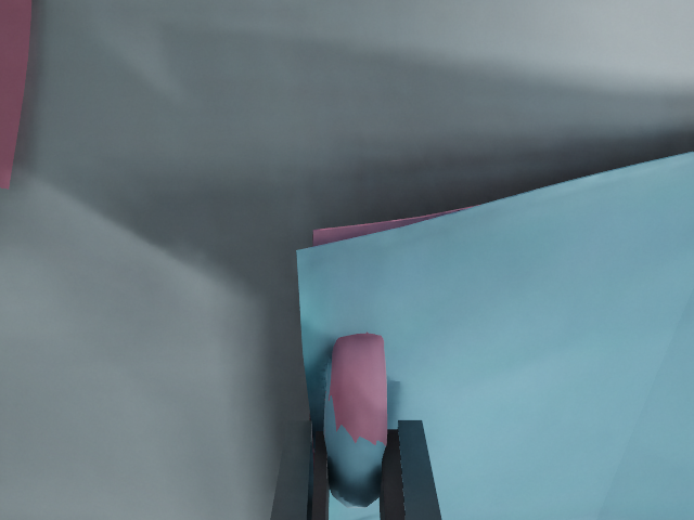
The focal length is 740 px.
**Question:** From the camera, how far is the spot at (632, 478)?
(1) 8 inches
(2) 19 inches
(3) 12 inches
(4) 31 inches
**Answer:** 1

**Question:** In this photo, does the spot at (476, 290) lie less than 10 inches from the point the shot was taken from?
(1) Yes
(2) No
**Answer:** 1

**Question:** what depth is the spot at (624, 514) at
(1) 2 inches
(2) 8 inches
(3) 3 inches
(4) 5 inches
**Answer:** 2

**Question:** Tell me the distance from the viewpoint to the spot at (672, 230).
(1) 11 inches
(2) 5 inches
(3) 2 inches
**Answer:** 2

